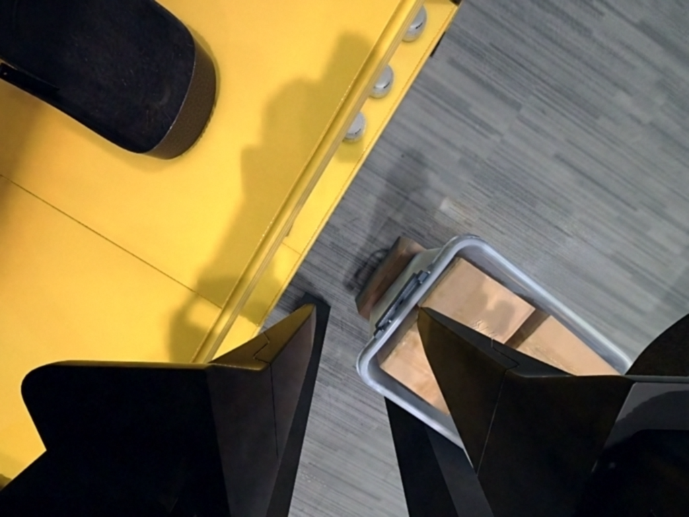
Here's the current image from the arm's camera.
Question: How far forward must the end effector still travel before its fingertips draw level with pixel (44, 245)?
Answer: 19.2 centimeters.

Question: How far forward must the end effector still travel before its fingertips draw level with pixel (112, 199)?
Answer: 19.9 centimeters.

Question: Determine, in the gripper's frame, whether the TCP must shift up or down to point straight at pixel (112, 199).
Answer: Up.

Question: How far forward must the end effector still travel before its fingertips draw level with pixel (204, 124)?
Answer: 20.0 centimeters.

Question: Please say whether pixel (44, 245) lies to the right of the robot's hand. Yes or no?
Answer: No.

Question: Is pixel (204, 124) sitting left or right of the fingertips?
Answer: Left.

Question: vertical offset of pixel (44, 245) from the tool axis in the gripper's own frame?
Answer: Down: 1.1 centimeters.

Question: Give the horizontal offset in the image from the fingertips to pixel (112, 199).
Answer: Left: 30.2 centimeters.

